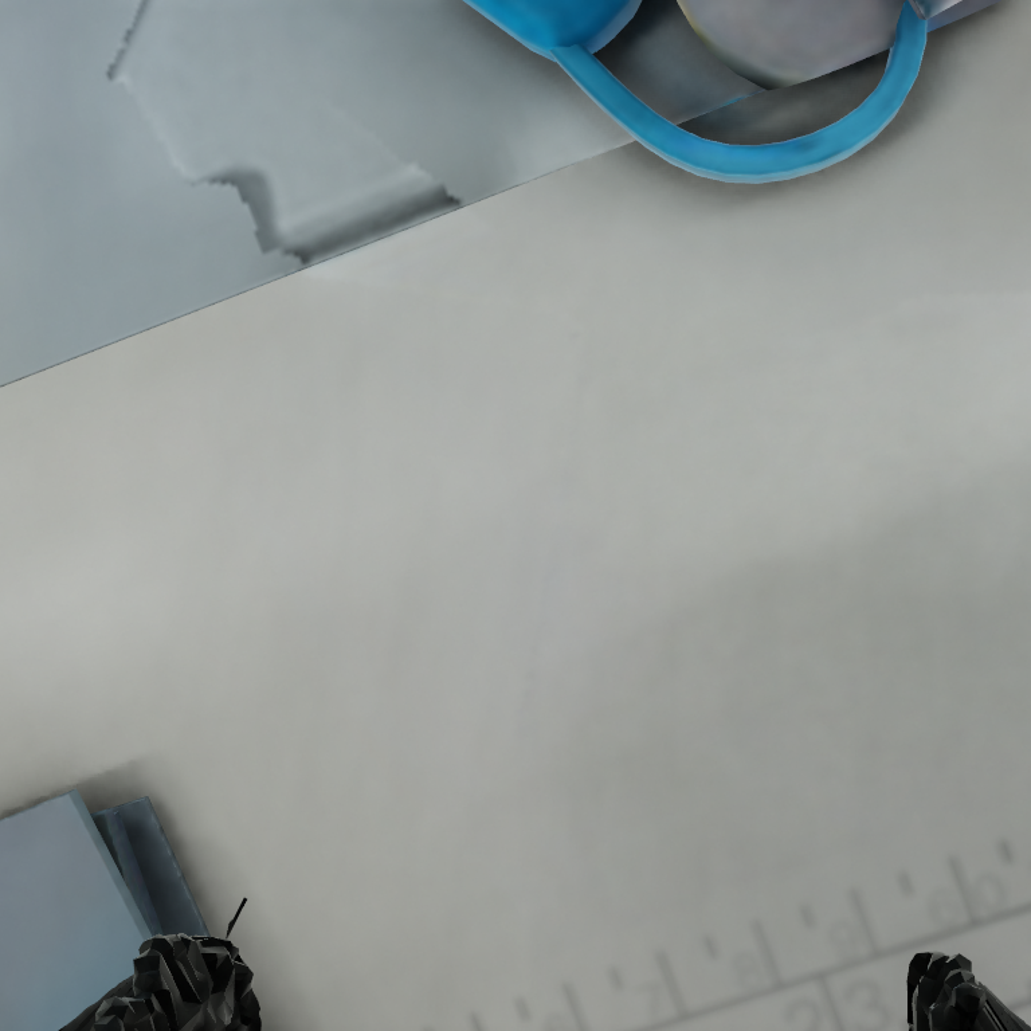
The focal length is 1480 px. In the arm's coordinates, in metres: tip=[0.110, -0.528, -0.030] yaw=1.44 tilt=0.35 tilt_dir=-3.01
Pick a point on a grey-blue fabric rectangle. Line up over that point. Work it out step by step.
Grey-blue fabric rectangle: pixel (105, 818)
Spot straight below the gripper: (643, 787)
Offset right in the picture: about -0.052 m
Offset up in the picture: about -0.005 m
Picture right, in the arm's axes = (cos(yaw), sin(yaw)) = (cos(1.44), sin(1.44)) = (0.130, 0.991)
Picture up, in the arm's axes = (-sin(yaw), cos(yaw)) = (-0.991, 0.130)
Move = offset right * picture right + offset up * picture up = -0.052 * (0.130, 0.991) + (-0.005) * (-0.991, 0.130) = (-0.002, -0.052) m
Target = tip + move = (0.110, -0.528) + (-0.002, -0.052) = (0.108, -0.580) m
Length of the move = sqrt((-0.002)^2 + (-0.052)^2) = 0.052 m
Lined up to begin with (within 0.02 m)? 0.052 >= 0.02, so no
